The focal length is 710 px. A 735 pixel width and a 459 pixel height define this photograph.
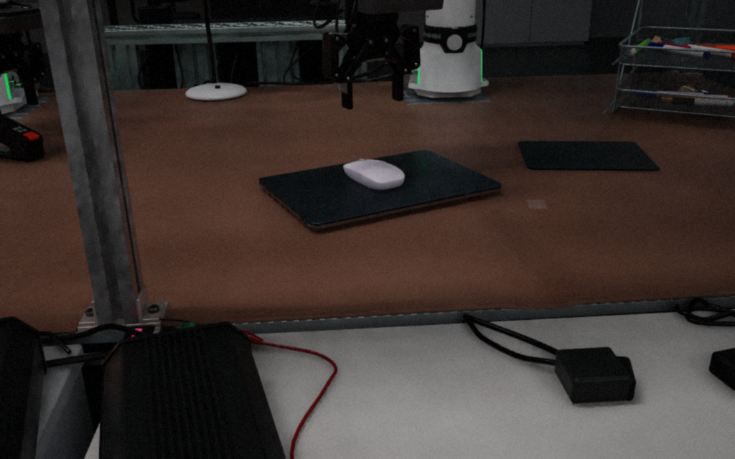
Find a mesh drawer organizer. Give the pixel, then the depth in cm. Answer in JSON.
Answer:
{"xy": [708, 51], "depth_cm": 128.2}

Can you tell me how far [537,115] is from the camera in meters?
1.478

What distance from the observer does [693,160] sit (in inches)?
46.53

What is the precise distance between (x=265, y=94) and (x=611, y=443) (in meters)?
1.338

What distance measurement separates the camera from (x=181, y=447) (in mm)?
459

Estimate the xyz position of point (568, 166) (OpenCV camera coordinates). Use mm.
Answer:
(324, -103, 1154)

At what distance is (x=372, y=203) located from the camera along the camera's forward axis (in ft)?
3.189

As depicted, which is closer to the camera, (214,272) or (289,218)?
(214,272)

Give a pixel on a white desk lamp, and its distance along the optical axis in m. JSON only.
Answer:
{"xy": [214, 95], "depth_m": 1.651}

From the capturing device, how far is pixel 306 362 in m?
0.661

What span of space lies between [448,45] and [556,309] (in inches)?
37.62

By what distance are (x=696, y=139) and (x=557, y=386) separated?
85.6 centimetres

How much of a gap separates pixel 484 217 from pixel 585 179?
0.233m

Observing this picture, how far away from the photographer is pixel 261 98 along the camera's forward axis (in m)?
1.675

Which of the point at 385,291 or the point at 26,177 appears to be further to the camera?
the point at 26,177

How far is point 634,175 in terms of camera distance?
1.116m

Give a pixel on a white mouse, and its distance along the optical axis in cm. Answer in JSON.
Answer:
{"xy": [363, 172], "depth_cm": 103.1}

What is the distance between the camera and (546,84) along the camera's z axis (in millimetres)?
1764

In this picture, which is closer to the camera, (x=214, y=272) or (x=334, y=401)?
(x=334, y=401)

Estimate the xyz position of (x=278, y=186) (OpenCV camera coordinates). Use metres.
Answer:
(-0.129, -0.062, 1.042)
